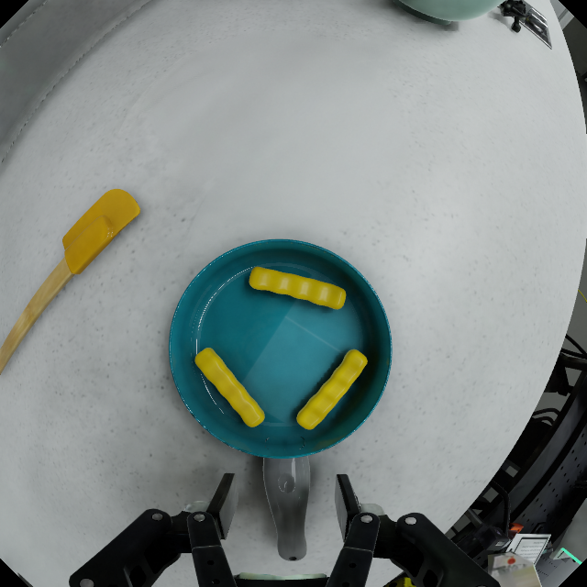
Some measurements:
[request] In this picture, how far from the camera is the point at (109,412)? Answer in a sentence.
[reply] The depth of the point at (109,412) is 5.9 inches.
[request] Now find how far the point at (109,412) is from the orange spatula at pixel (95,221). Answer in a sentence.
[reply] The segment joining the orange spatula at pixel (95,221) and the point at (109,412) has a length of 5.3 inches.
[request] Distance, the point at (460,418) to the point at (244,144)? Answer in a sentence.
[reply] distance from the point at (460,418) to the point at (244,144) is roughly 9.4 inches
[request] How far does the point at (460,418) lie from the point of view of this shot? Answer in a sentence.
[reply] Looking through the camera, the point at (460,418) is about 6.0 inches away.
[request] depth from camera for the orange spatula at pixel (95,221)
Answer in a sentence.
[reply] The depth of the orange spatula at pixel (95,221) is 5.9 inches.
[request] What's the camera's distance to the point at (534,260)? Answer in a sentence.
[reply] The range from the camera to the point at (534,260) is 6.2 inches.
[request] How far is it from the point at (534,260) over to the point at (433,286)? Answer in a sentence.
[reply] Measured in 3D, the distance from the point at (534,260) to the point at (433,286) is 4.3 inches.
